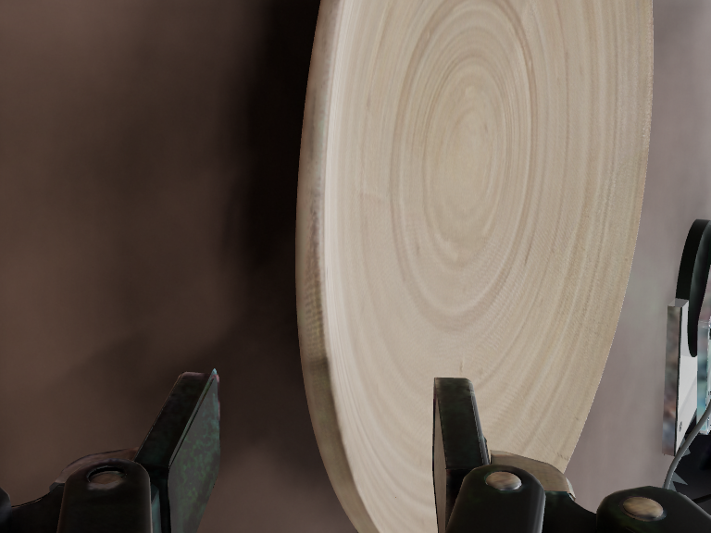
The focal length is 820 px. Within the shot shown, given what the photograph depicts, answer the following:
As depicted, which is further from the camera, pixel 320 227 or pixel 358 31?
pixel 358 31

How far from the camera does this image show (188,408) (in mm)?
144

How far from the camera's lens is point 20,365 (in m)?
0.176

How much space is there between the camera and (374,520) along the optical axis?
0.718ft

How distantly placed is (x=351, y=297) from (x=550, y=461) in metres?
0.177

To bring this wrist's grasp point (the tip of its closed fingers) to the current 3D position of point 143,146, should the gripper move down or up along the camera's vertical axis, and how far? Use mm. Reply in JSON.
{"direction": "up", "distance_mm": 61}

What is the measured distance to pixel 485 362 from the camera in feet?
1.129

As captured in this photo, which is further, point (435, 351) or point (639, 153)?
point (639, 153)

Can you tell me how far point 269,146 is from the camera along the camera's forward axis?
0.238 metres

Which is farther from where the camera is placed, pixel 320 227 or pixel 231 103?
pixel 231 103

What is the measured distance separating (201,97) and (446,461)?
125 millimetres

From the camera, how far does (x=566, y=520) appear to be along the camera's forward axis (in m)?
0.117

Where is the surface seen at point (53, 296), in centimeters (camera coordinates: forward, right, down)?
(18.1, -6.7, 0.7)

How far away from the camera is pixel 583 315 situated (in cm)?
40.7

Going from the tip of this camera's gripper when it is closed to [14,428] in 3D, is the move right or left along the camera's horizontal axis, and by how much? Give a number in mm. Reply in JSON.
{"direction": "left", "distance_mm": 69}

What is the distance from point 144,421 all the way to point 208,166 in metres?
0.068

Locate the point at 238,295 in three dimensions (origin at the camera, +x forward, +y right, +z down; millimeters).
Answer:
(234, -34, 8)

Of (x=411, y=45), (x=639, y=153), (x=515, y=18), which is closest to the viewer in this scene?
(x=411, y=45)

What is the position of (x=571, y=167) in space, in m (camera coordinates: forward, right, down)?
(0.397, 0.105, -0.048)

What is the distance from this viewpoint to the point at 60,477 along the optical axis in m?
0.128

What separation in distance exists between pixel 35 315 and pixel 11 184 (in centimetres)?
2.9

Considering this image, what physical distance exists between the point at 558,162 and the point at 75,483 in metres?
0.316

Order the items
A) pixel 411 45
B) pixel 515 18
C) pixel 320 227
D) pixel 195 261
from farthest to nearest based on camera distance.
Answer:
pixel 515 18
pixel 411 45
pixel 195 261
pixel 320 227

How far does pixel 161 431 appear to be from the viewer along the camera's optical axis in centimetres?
13.6

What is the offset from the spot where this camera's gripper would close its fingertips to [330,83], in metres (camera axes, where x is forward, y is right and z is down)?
(0.011, -0.001, -0.071)

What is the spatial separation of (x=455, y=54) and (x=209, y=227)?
0.412 ft

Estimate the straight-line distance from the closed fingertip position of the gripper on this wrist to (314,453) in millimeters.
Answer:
118
